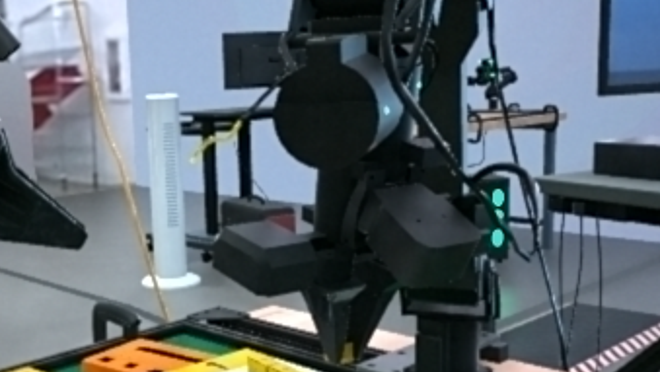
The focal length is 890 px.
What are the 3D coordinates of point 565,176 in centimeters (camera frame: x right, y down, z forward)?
(34.2, -1.2, 139.9)

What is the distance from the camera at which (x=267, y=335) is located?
3.610ft

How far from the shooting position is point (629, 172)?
134.9cm

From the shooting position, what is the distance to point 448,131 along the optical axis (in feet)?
2.646

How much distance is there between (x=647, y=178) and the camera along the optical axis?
1.327 meters

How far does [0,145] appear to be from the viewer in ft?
1.375

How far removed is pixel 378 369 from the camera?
0.919 meters

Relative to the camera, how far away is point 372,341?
1098 millimetres

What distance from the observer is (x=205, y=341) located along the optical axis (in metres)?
1.075

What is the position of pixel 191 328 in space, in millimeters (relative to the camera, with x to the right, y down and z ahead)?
(-174, 179, 1095)

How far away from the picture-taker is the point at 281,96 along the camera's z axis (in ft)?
1.550
